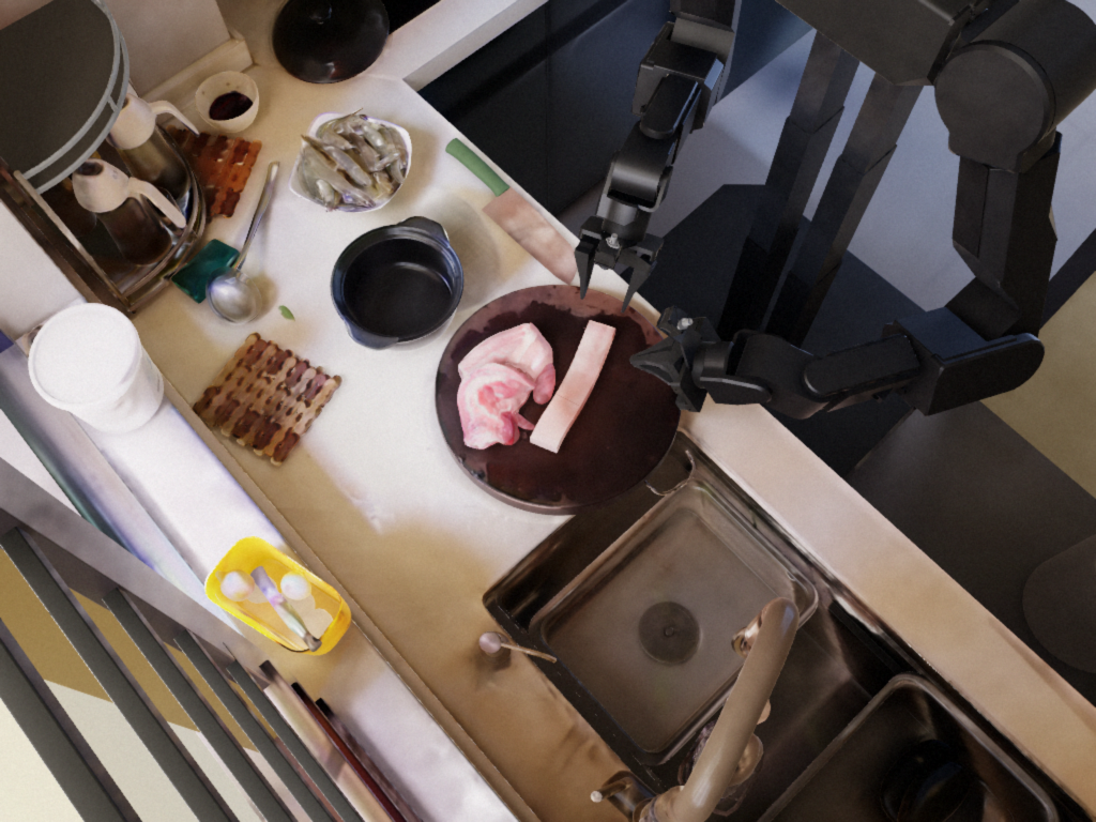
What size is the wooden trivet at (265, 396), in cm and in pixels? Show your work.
Actual size ≈ 13.9 cm
Edges: (235, 437), (295, 357)
Size in pixels = sqrt((295 - 235)^2 + (437 - 357)^2) = 100 px
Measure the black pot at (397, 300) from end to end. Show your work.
Actual size ≈ 18.3 cm
Edges: (339, 316), (459, 258)
Size in pixels = sqrt((459 - 339)^2 + (316 - 258)^2) = 133 px
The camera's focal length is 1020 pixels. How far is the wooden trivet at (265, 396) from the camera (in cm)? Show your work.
Depth = focal length * actual size / size in pixels = 1020 * 13.9 / 100 = 141.8 cm
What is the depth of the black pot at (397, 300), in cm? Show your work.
Depth = focal length * actual size / size in pixels = 1020 * 18.3 / 133 = 140.3 cm
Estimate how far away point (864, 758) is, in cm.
133.7
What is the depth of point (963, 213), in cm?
111.5
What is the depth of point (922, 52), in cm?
101.3
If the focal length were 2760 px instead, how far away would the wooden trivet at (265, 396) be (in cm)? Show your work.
Depth = focal length * actual size / size in pixels = 2760 * 13.9 / 100 = 383.6 cm
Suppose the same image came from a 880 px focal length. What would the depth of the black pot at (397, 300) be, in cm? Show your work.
Depth = focal length * actual size / size in pixels = 880 * 18.3 / 133 = 121.1 cm
